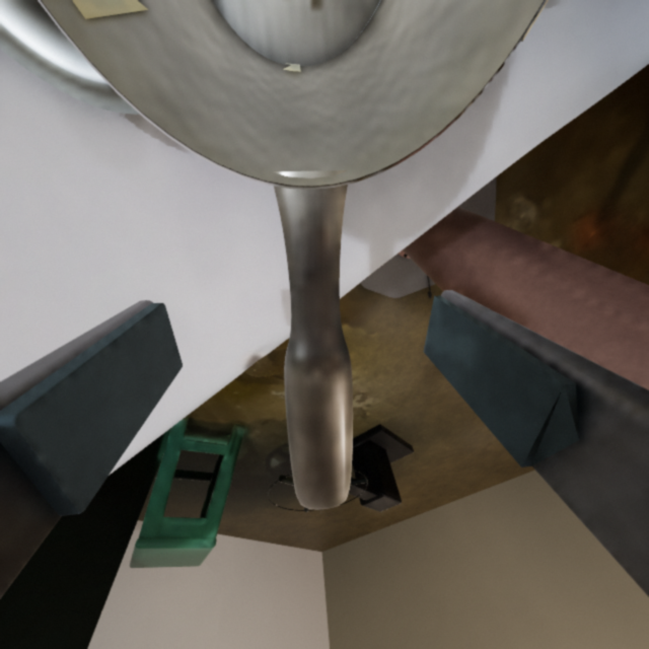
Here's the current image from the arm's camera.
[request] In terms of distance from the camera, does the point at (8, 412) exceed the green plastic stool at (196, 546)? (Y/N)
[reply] N
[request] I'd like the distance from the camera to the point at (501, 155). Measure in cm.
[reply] Roughly 11.8 cm from the viewpoint.
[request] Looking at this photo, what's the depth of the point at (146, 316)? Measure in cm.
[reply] That's 6.2 cm.
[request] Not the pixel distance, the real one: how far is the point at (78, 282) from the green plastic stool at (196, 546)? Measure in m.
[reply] 1.244 m
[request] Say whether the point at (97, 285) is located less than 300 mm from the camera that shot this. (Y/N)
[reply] Y
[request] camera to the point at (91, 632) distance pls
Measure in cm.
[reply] The camera is 76.1 cm from the point at (91, 632).
